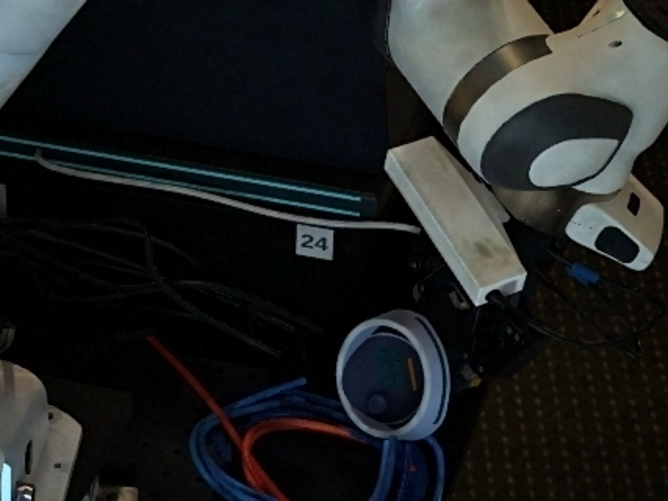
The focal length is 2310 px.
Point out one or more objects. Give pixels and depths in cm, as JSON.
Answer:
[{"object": "white vr hand controller", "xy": [380, 393], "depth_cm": 171.1}, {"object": "blue cable hank", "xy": [299, 382], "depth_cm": 174.3}]

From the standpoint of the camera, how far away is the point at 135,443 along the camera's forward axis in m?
1.684

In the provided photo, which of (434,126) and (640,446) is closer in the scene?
(434,126)

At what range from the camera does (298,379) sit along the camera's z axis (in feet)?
5.721

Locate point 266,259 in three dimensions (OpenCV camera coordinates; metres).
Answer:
(-0.053, 0.007, 1.805)

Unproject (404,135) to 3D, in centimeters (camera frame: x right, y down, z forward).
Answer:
(5.6, -9.1, 183.0)

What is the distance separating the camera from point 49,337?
1787 mm

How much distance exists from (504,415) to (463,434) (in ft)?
3.682

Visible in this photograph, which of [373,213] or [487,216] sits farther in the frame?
[373,213]

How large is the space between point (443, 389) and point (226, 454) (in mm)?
165

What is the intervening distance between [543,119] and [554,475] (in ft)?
4.381

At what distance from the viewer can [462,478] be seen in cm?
274.0

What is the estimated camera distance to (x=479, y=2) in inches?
59.32

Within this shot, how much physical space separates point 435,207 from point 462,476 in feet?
3.944

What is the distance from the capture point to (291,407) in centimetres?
174.6

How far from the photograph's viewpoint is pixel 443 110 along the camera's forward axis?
151.0cm

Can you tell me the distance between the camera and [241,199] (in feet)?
5.902

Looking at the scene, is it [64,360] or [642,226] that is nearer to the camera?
[642,226]
